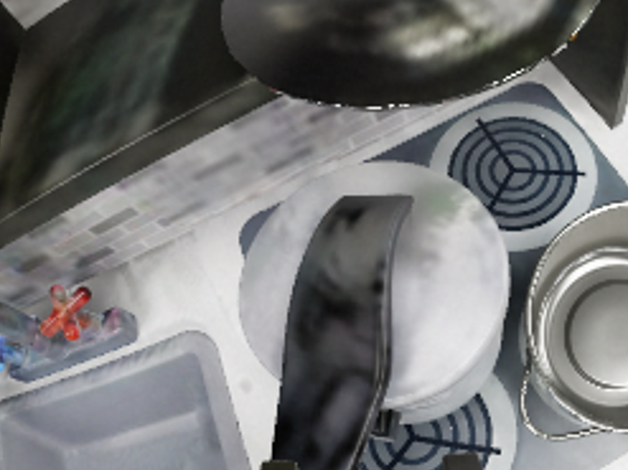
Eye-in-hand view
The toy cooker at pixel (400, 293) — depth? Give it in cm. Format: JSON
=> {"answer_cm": 20.6}
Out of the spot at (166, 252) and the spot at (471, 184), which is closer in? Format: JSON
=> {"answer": "spot at (471, 184)"}
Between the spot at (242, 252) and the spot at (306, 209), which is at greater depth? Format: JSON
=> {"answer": "spot at (242, 252)"}
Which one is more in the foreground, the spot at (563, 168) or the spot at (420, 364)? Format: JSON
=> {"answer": "spot at (420, 364)"}
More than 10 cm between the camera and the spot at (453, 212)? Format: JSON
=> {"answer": true}
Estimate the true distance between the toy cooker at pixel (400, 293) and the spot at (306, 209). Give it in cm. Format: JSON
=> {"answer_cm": 6.6}
